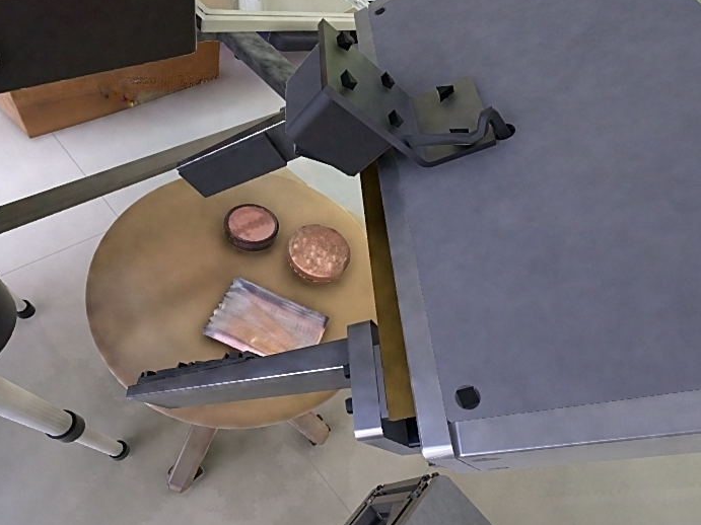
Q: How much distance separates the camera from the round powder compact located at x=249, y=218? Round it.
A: ~44 cm
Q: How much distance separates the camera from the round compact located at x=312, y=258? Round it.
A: ~43 cm
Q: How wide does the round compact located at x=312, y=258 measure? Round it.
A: ~7 cm
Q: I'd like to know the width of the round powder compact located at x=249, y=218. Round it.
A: ~6 cm
